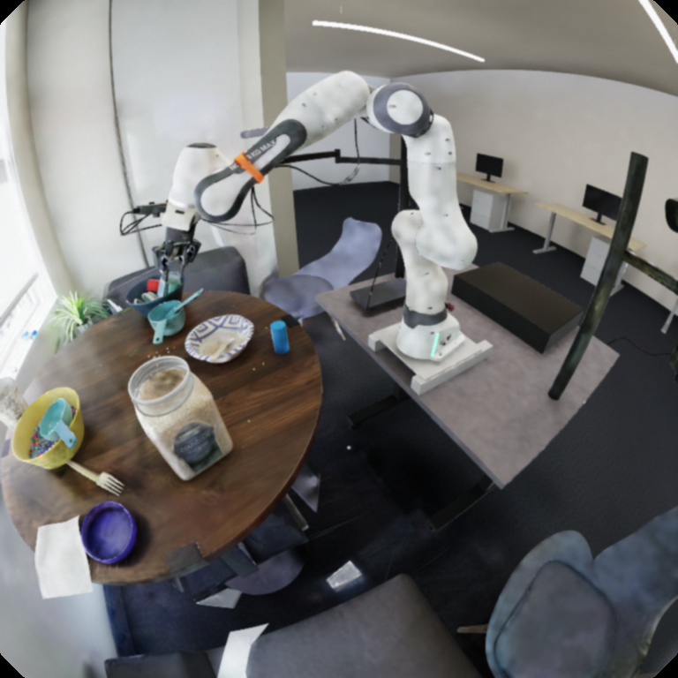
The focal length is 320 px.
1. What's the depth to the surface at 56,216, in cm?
136.8 centimetres.
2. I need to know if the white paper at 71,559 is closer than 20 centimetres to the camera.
Nope.
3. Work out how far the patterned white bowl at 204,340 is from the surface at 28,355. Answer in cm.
117.5 centimetres.
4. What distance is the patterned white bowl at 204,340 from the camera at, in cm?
64.8 centimetres.
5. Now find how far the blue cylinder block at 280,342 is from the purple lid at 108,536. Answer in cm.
45.5 centimetres.
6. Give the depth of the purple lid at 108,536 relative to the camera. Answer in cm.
30.4 centimetres.
